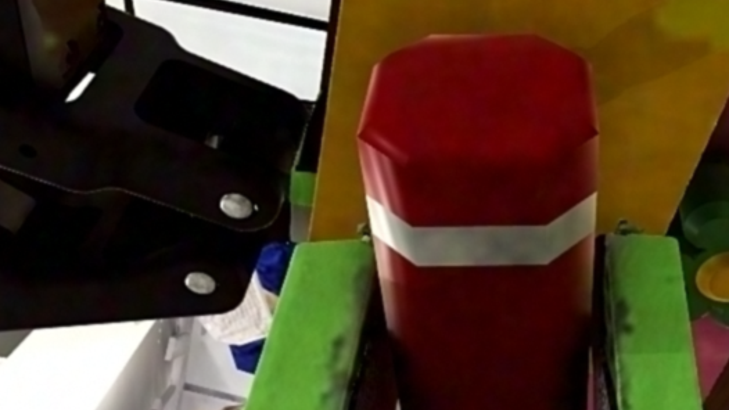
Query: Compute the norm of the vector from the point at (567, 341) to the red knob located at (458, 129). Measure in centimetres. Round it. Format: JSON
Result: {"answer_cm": 2}
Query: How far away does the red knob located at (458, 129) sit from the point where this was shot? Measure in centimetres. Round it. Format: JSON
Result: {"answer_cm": 7}
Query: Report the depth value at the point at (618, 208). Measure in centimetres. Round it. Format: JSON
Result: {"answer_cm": 13}
